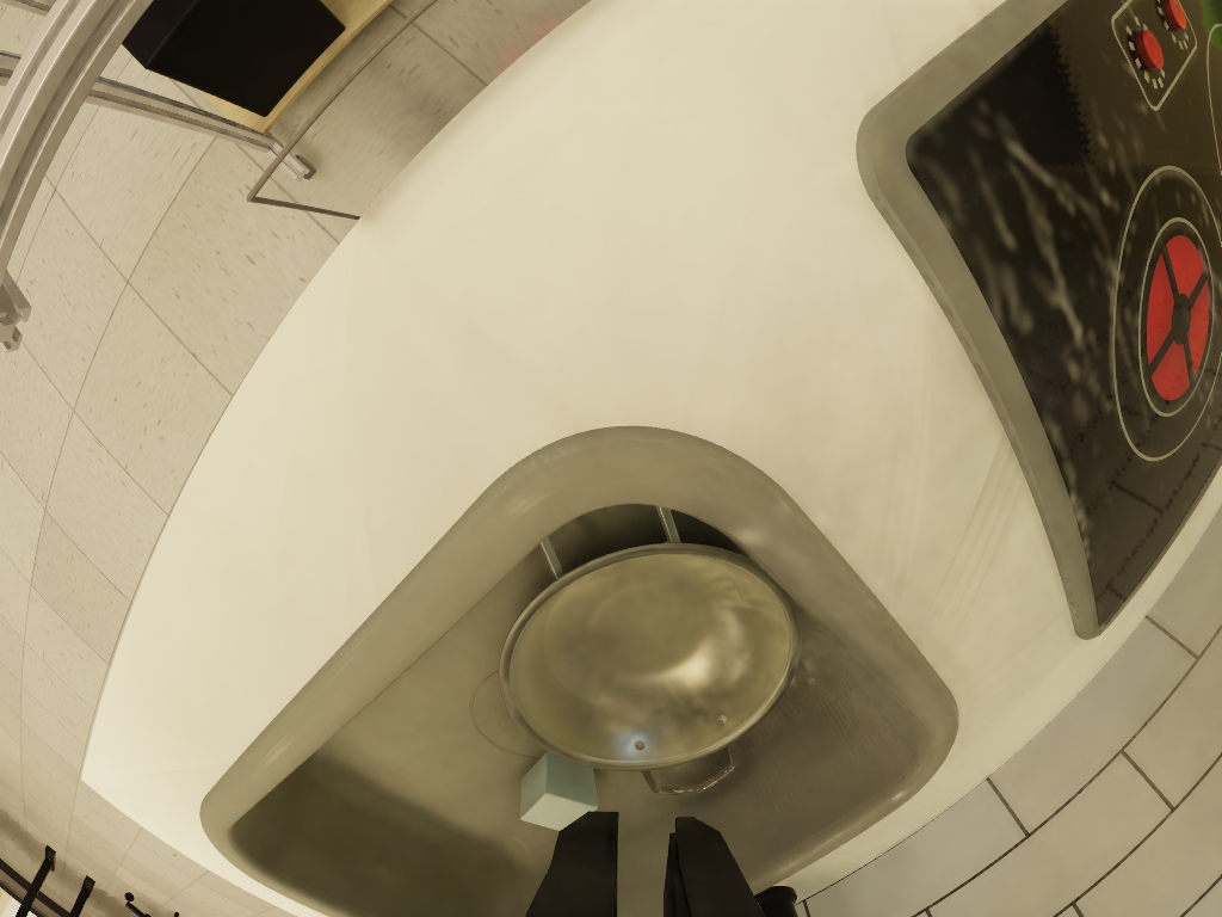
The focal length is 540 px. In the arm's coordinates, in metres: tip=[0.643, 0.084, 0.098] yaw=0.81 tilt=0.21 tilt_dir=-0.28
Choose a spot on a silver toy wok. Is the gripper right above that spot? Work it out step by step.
Silver toy wok: pixel (585, 644)
Spot straight below the gripper: (604, 622)
Error right in the image ≈ -0.007 m
Error up in the image ≈ -0.010 m
Image right, in the arm's axes = (cos(yaw), sin(yaw)) = (cos(0.81), sin(0.81)) = (0.689, 0.724)
Image up, in the arm's axes = (-sin(yaw), cos(yaw)) = (-0.724, 0.689)
Move = error right · image right + error up · image up = -0.007 · (0.689, 0.724) + (-0.010) · (-0.724, 0.689) = (0.002, -0.012) m
New position = tip + move = (0.643, 0.084) + (0.002, -0.012) = (0.645, 0.072) m
Length of the move = √(0.002² + (-0.012)²) = 0.012 m
Lined up (within 0.02 m)? 0.012 < 0.02, so yes
